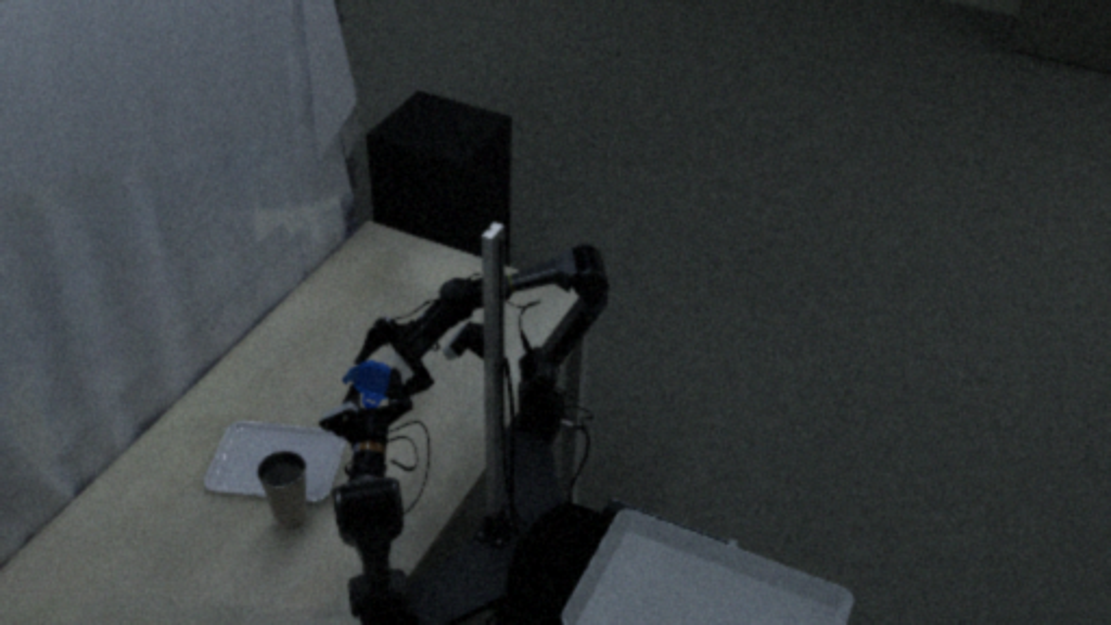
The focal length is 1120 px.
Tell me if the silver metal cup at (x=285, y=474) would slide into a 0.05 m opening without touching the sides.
no
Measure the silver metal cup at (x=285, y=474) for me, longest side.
0.15 m
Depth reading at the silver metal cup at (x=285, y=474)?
2.13 m
